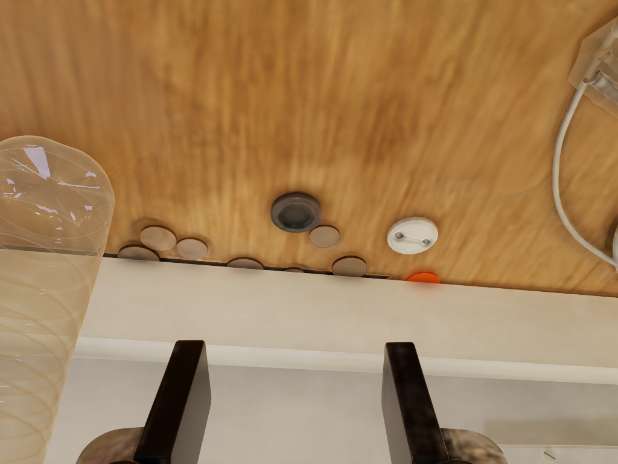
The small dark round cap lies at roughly 26.9 cm from the camera.
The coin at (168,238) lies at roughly 28.6 cm from the camera.
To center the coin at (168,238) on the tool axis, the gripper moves 7.5 cm left and 3.7 cm down.
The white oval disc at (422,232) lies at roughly 28.3 cm from the camera.
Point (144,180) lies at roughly 25.7 cm from the camera.
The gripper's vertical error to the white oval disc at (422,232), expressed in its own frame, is 3.3 cm down.
